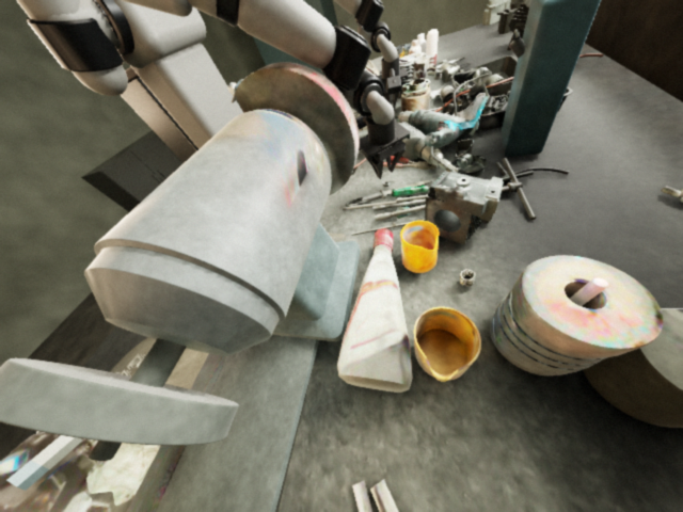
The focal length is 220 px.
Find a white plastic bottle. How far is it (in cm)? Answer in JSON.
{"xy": [380, 358], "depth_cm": 26.4}
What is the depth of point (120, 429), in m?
0.113
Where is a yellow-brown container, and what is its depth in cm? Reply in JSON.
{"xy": [434, 340], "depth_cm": 31.3}
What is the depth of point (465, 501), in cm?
22.1
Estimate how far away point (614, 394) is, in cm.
22.3
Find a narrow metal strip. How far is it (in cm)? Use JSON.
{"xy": [359, 486], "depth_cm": 24.2}
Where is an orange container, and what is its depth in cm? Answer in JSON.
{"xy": [424, 241], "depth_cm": 40.1}
